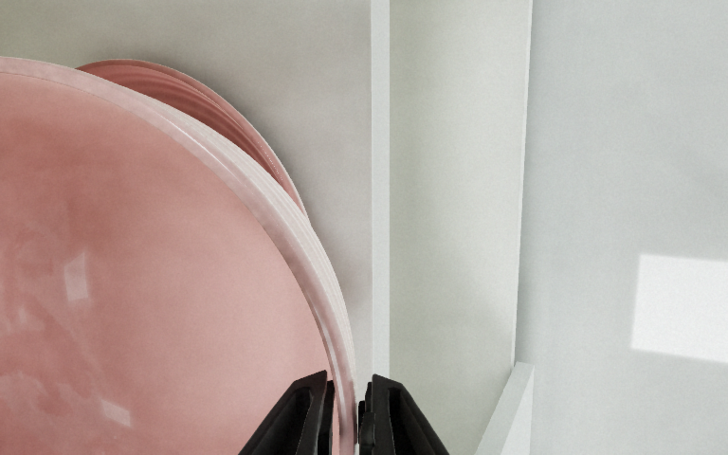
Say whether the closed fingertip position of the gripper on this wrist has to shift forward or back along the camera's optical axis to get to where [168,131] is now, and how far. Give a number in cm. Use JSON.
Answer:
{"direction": "back", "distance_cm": 2.3}

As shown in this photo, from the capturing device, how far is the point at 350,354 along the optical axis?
119 mm

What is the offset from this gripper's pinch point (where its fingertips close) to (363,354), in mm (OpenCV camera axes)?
(3, 13, 92)

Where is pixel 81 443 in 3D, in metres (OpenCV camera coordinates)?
(-0.094, 0.072, 0.189)

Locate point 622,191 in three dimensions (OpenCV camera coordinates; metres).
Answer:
(0.254, -0.036, 0.559)

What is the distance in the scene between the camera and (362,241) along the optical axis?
210 mm

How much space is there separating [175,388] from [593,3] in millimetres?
517

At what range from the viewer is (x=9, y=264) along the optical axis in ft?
0.60

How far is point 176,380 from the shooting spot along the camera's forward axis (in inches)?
7.71

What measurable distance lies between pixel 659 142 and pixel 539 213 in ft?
0.42

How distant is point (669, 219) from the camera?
54.6 cm

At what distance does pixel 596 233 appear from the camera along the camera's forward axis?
1.891ft

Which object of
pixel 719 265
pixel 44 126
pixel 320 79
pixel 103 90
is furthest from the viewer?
pixel 719 265

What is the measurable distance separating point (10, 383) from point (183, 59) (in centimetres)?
13.3

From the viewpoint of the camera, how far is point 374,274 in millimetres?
213

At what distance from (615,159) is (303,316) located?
0.47 m

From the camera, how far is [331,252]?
21.7 cm

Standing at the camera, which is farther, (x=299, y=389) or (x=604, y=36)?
(x=604, y=36)

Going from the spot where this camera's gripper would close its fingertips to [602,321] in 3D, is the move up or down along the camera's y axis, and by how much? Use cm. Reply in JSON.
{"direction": "down", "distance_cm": 6.2}

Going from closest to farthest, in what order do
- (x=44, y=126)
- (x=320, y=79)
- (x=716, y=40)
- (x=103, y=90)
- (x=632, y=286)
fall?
(x=103, y=90)
(x=44, y=126)
(x=320, y=79)
(x=716, y=40)
(x=632, y=286)

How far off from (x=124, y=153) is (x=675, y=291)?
0.55 metres

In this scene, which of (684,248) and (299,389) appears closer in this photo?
(299,389)

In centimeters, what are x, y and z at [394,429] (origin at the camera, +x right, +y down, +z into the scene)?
(0.6, 3.9, 11.1)

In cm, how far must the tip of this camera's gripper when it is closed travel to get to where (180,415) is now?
9.4

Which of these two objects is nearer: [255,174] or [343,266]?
[255,174]

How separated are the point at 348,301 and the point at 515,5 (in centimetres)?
32.9

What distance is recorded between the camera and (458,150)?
48.6 centimetres
